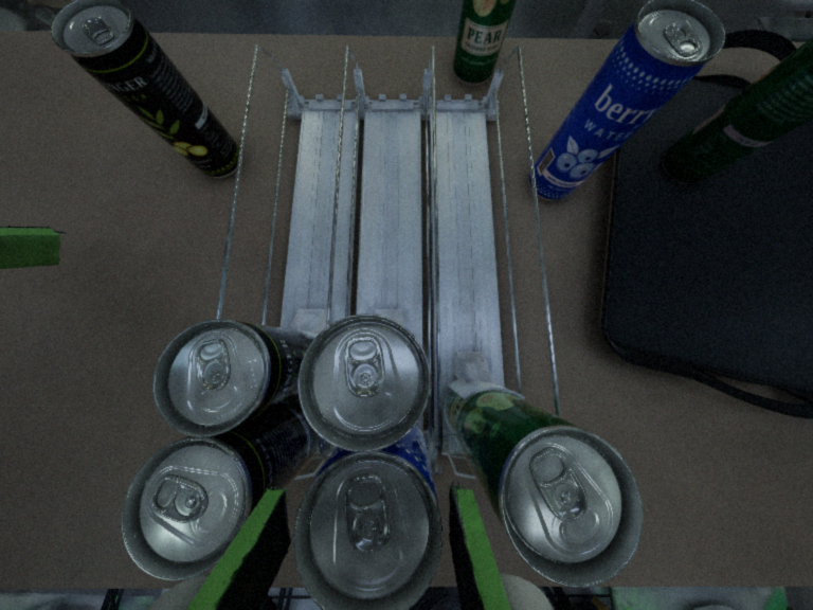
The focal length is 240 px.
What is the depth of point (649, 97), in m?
0.157
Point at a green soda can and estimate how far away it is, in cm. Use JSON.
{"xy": [754, 119], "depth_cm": 20.2}
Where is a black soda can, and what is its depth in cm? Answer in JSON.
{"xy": [143, 78], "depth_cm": 17.6}
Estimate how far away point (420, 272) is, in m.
0.240
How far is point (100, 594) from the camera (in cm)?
30.6
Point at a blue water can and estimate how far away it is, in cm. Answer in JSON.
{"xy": [655, 75], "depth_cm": 14.6}
